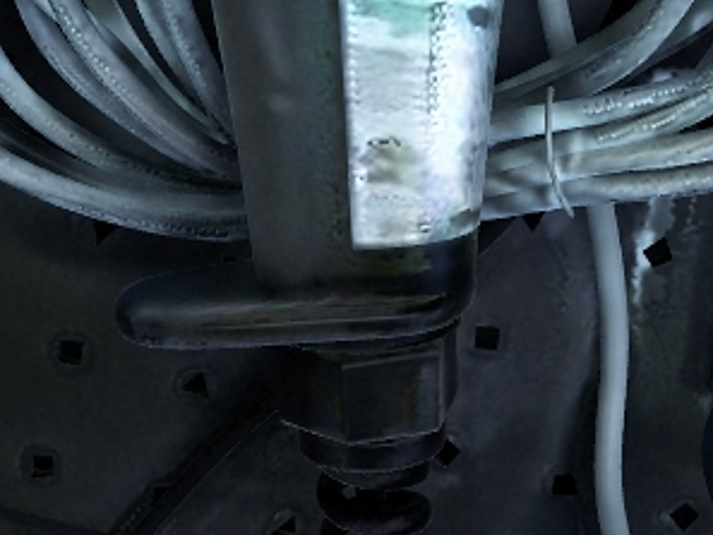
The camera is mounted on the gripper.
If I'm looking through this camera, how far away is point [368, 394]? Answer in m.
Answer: 0.182 metres
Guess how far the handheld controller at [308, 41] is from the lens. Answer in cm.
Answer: 16.2 centimetres
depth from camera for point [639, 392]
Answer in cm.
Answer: 23.7 centimetres
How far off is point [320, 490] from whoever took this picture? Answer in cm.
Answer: 19.9 centimetres
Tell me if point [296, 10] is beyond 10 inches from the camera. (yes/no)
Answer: no
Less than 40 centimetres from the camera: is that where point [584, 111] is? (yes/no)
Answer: yes
